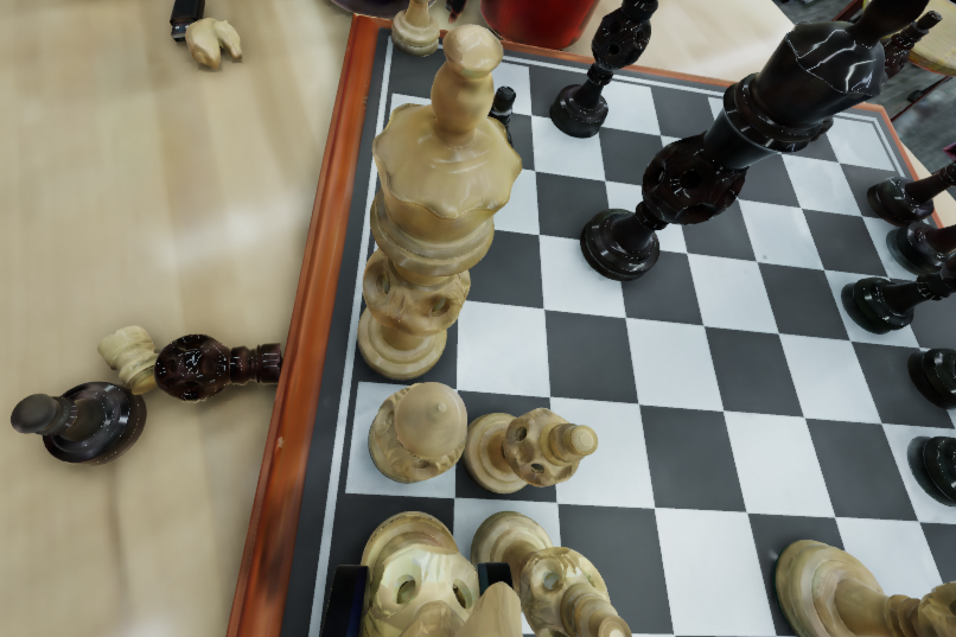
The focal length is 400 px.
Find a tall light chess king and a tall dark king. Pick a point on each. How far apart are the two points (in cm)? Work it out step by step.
Tall light chess king: at (415, 292), depth ≈ 10.3 cm
Tall dark king: at (778, 96), depth ≈ 10.9 cm
Offset across the image ≈ 11.2 cm
Depth offset = 10.9 - 10.3 = 0.6 cm
Total distance = sqrt(offset across the image^2 + depth offset^2) = sqrt(11.2^2 + 0.6^2) = 11.2 cm
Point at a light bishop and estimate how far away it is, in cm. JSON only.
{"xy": [425, 416], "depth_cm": 7.3}
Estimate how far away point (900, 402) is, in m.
0.188
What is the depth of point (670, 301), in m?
0.192
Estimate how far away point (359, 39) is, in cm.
23.4
